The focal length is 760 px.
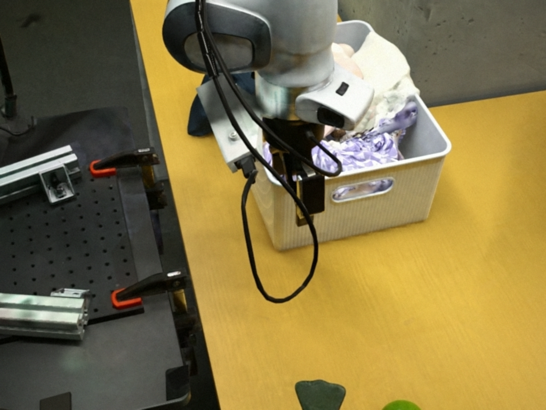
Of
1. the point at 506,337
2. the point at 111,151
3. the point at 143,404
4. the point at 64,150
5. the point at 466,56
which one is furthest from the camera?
the point at 466,56

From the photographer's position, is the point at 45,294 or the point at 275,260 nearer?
the point at 45,294

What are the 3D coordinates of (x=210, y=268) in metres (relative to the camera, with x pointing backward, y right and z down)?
(-1.193, -0.098, 0.100)

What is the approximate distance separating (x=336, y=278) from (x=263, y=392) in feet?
0.753

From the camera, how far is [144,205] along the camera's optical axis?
117.5cm

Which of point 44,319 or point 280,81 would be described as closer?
point 280,81

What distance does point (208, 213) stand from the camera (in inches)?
50.18

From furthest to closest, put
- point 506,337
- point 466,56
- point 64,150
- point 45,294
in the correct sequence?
point 466,56 > point 64,150 > point 506,337 > point 45,294

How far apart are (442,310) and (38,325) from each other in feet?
1.916

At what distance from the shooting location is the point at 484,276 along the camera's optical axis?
119.1 cm

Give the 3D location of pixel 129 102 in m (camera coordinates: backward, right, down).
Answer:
(-2.671, -0.505, -0.360)

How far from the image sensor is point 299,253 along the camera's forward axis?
3.992 feet

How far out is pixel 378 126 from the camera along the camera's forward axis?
124.5 cm

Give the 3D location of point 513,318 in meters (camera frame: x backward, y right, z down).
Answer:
(-1.135, 0.360, 0.171)

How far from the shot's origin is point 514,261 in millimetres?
1213

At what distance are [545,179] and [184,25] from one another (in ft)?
2.764

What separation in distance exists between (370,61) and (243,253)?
1.326ft

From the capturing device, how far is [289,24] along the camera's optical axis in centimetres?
74.2

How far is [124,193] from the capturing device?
1193 millimetres

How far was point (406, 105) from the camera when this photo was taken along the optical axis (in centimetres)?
124.8

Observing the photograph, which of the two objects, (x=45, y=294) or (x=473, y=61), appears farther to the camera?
(x=473, y=61)

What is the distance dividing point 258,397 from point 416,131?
51.6 centimetres

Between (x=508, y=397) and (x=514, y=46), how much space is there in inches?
27.43
